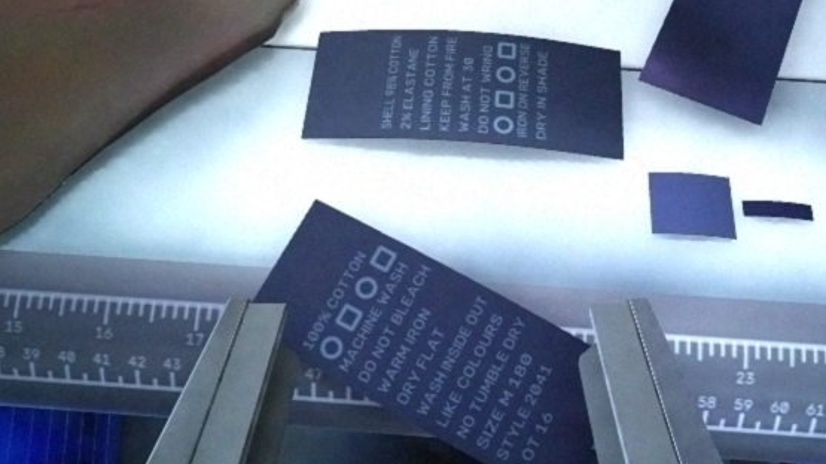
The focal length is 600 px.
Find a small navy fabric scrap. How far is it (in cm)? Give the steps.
Pixel: (700, 214)
Opposite edges: (650, 205), (732, 205)
Size in the image = 732 - 650 = 82 px
Physical size: about 2.4 cm
Depth = focal length * physical size / size in the image = 600 * 2.4 / 82 = 17.6 cm
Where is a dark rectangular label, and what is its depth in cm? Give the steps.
Pixel: (377, 324)
Opposite edges: (401, 416), (476, 281)
Size in the image = sqrt((476 - 401)^2 + (416 - 281)^2) = 154 px
Physical size: about 4.0 cm
Depth = focal length * physical size / size in the image = 600 * 4.0 / 154 = 15.6 cm
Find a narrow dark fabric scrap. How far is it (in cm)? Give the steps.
Pixel: (753, 205)
Opposite edges: (742, 207), (812, 212)
Size in the image = sqrt((812 - 742)^2 + (212 - 207)^2) = 70 px
Physical size: about 2.0 cm
Depth = focal length * physical size / size in the image = 600 * 2.0 / 70 = 17.1 cm
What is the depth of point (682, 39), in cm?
19.7
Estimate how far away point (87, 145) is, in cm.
17.7
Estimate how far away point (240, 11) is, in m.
0.192
